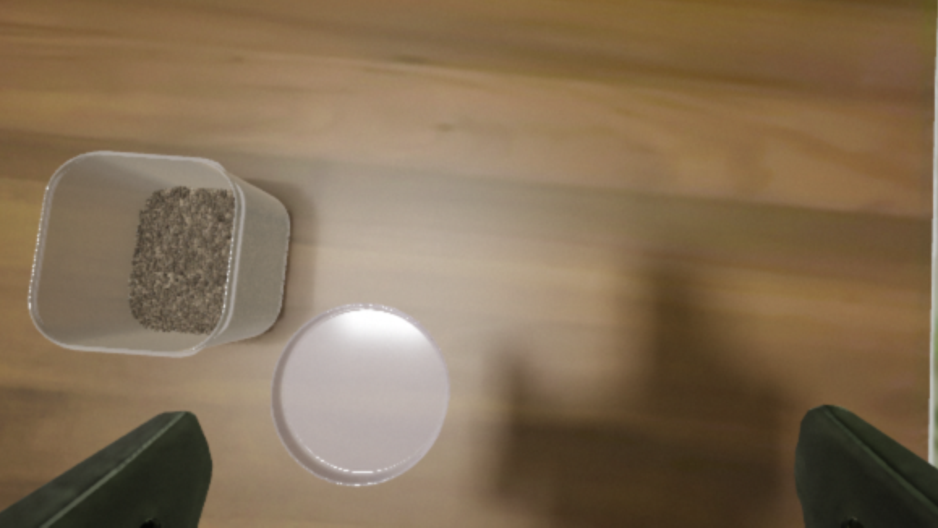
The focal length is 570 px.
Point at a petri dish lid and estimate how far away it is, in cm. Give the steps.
Location: (376, 379)
Edges: (360, 303), (360, 485)
Span in pixels = 485 − 303 = 182 px
True span ≈ 9.3 cm
Depth = focal length × true span / span in pixels = 570 × 9.3 / 182 = 29.1 cm
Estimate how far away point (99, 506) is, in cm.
6.6
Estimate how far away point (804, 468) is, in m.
0.089
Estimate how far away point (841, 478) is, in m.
0.078
